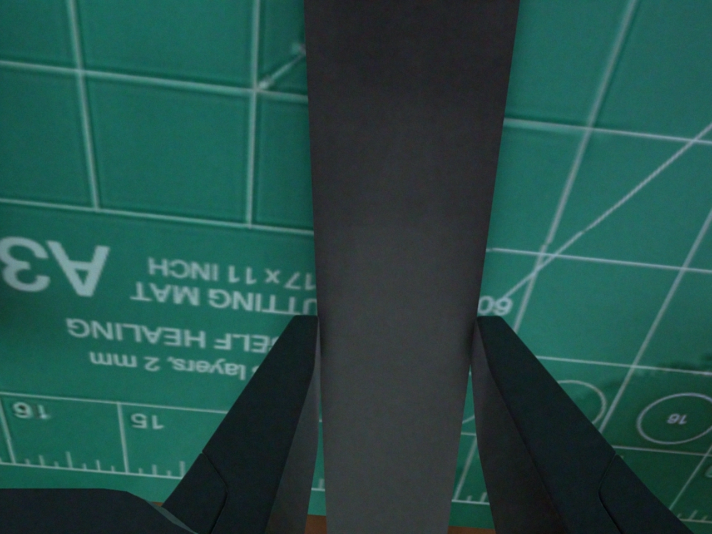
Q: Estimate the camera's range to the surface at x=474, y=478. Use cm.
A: 18.1 centimeters
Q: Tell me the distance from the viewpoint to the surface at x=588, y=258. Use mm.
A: 138 millimeters
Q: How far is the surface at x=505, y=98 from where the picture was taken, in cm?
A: 10.1 centimeters
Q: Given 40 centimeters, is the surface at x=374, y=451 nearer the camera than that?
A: yep
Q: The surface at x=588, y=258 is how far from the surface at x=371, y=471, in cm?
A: 5.8 centimeters
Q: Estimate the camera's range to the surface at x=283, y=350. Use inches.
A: 4.6 inches
